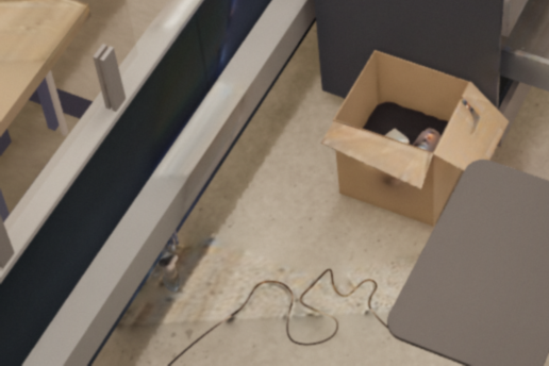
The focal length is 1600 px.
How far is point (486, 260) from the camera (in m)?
3.848
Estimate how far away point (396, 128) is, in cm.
472.8
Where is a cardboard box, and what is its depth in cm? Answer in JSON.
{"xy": [472, 116], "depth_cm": 455.6}
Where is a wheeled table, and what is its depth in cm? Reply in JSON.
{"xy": [489, 227], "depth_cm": 391.0}
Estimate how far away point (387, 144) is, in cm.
445.8
